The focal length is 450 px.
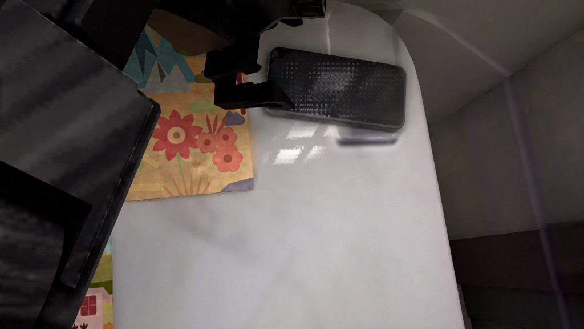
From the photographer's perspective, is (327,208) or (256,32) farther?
(327,208)

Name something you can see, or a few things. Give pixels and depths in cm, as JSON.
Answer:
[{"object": "black phone", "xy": [359, 95], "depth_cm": 55.3}]

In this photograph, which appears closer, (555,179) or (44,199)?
(44,199)

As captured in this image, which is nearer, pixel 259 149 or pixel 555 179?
pixel 259 149

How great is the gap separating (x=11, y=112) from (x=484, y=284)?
1176 mm

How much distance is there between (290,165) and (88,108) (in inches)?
12.62

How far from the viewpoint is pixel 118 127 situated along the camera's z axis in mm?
239

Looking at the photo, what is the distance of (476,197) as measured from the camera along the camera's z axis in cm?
115.1

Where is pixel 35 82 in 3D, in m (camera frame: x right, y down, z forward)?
(-0.120, -0.038, 0.212)

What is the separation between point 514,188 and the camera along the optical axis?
39.54 inches

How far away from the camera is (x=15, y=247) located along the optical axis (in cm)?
18.8

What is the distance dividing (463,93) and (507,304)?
0.511 meters

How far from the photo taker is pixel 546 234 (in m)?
0.914

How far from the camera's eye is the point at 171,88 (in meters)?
0.527

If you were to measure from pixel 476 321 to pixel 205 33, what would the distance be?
3.793 feet

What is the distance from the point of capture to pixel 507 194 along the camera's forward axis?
3.380ft

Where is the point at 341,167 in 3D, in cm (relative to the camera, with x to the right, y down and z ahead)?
(5.9, 0.3, 54.1)

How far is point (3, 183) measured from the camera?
216 mm
